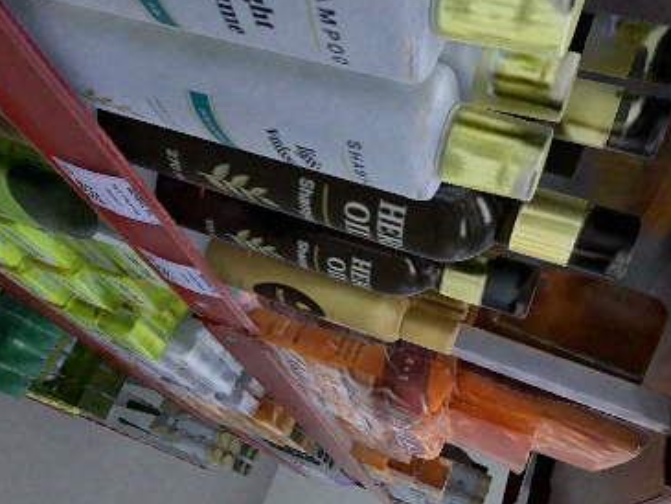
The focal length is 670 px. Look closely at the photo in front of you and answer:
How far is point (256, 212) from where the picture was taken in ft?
1.03

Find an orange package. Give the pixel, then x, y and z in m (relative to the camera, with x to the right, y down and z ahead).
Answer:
(383, 381), at (0.031, 0.086, 0.435)

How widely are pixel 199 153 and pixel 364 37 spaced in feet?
0.43

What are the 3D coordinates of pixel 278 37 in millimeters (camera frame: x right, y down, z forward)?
(-14, -52, 165)

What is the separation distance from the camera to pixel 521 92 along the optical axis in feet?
0.70

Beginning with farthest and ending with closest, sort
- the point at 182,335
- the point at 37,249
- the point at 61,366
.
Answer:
the point at 61,366, the point at 182,335, the point at 37,249

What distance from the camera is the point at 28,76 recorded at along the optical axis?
229 millimetres

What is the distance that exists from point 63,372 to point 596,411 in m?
0.77

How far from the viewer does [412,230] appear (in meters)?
0.24

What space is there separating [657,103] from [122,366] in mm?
873

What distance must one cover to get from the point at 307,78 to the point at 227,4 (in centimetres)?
3.5

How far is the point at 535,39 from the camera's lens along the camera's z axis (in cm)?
14.0

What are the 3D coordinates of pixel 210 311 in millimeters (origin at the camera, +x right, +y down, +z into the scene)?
(-84, 40, 445)

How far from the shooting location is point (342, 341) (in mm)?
453

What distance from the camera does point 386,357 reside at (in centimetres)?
44.2

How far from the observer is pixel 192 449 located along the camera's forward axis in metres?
1.62

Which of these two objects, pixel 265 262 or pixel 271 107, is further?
pixel 265 262

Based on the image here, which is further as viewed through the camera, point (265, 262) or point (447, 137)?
point (265, 262)
